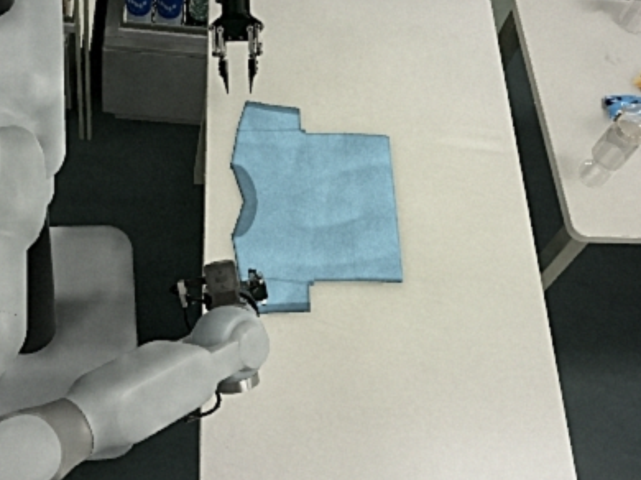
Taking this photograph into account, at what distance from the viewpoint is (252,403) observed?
1518 millimetres

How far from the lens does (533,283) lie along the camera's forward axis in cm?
171.5

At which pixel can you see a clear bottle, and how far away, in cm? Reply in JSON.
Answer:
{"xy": [594, 173], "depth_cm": 179.5}

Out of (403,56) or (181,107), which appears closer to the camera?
(403,56)

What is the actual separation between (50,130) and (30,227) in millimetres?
162

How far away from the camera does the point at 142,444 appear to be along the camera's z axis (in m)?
2.21

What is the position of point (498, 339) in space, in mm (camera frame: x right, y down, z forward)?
(296, 165, 1652)

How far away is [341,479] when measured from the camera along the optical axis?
149.0cm

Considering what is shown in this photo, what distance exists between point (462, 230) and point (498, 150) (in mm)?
198

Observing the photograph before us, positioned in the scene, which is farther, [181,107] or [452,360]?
[181,107]

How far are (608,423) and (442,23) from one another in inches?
43.69

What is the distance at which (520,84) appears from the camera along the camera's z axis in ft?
9.57

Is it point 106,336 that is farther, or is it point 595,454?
point 595,454

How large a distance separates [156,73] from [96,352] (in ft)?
2.44

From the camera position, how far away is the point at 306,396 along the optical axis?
154.0cm

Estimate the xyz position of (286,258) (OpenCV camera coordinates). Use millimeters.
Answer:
(-57, 31, 1641)

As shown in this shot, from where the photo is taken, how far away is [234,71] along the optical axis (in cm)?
181.0

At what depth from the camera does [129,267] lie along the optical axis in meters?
2.14
